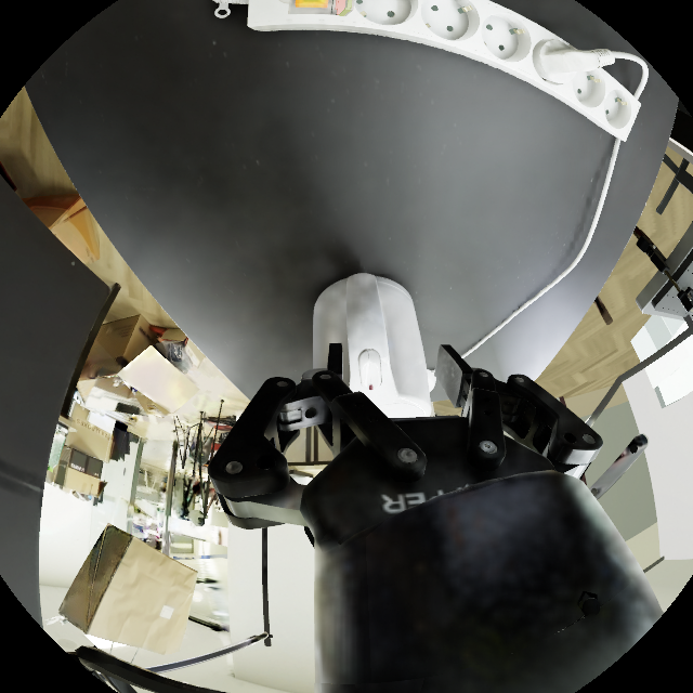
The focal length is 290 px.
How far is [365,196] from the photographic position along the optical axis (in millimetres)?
245

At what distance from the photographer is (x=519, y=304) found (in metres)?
0.377

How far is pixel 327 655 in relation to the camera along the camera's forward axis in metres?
0.028

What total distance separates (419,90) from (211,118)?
0.562 ft

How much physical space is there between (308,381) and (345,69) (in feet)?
0.744

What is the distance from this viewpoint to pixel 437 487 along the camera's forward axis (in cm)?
6.9

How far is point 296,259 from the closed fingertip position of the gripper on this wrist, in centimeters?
18.8

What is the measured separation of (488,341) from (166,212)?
0.508 metres

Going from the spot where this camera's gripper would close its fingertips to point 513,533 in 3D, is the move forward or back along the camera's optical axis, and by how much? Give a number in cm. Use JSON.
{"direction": "back", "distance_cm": 14.3}

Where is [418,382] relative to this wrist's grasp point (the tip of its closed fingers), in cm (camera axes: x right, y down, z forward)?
(4.2, 2.9, 8.9)

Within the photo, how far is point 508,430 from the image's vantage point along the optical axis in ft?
0.399

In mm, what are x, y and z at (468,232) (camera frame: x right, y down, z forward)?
(134, -125, 277)

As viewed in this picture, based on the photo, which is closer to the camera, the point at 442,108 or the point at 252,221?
the point at 442,108

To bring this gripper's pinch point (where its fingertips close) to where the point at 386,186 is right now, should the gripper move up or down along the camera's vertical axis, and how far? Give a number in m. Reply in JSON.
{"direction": "up", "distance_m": 0.155}

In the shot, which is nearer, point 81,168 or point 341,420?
point 341,420

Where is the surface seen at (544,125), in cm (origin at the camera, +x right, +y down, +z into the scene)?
(18.3, -20.5, 16.2)

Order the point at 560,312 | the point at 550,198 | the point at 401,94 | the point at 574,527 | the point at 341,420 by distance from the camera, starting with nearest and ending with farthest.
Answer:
the point at 574,527 < the point at 341,420 < the point at 401,94 < the point at 550,198 < the point at 560,312

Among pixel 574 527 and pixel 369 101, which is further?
pixel 369 101

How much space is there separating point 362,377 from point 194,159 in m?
0.246

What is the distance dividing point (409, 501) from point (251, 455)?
0.047 metres

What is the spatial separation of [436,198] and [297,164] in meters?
0.137

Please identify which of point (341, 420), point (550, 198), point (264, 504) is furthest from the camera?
point (550, 198)

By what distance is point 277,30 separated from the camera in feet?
0.365

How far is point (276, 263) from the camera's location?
310 millimetres

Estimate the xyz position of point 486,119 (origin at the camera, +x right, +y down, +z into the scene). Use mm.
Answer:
(121, -196, 171)

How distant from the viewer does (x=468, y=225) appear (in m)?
0.270

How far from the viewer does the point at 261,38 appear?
0.376 feet
